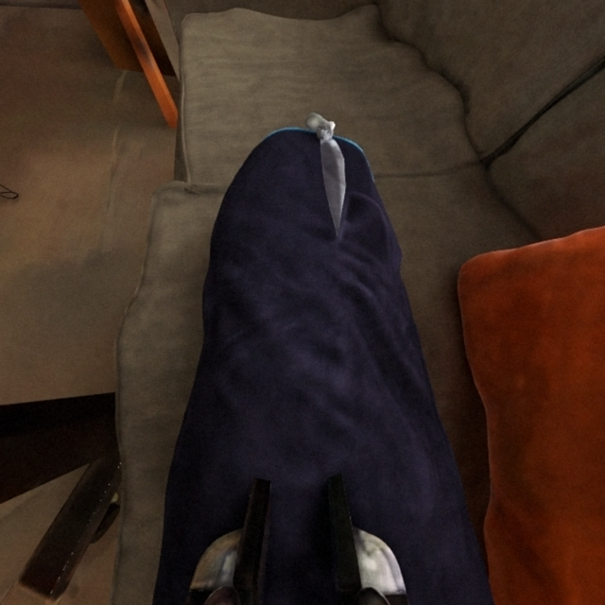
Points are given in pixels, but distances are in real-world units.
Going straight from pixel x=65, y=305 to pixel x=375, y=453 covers 1129 mm.
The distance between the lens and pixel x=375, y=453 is 87 mm.
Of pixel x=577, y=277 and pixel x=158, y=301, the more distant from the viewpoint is pixel x=158, y=301.
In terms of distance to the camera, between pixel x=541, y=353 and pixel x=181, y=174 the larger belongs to pixel x=181, y=174.
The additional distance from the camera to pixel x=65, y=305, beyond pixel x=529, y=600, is 592 mm.
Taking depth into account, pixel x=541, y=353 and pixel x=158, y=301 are 390 mm apart.
